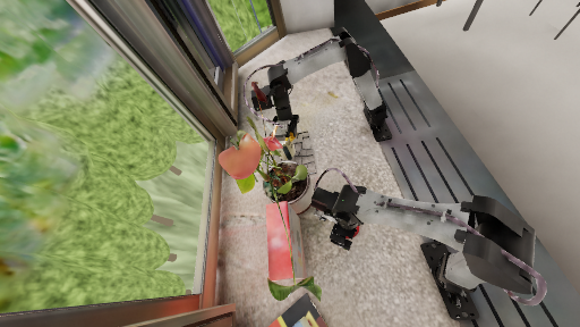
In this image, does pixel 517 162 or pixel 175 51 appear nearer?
pixel 175 51

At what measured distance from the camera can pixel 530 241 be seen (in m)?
0.291

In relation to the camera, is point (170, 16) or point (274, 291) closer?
point (274, 291)

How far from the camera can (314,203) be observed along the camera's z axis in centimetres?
54.7

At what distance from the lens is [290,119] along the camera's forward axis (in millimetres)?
733

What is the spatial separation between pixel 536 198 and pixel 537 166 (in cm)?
25.2

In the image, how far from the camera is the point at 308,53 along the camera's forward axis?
592 mm

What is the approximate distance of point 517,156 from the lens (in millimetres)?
1459

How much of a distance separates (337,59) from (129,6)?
0.588 metres

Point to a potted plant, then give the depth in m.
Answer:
(246, 160), 0.382 m

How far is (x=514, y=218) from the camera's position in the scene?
0.954 feet

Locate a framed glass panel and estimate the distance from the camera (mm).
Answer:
(205, 43), 868 mm

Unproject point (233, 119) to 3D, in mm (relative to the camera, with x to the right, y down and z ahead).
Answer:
(-275, -214, 983)

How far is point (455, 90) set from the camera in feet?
6.068

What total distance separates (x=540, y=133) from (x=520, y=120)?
14.9cm

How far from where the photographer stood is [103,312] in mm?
380

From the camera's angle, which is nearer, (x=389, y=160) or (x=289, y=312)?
(x=289, y=312)

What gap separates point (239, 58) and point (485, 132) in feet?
6.460

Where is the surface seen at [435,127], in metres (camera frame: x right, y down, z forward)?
(0.615, -0.151, 0.846)
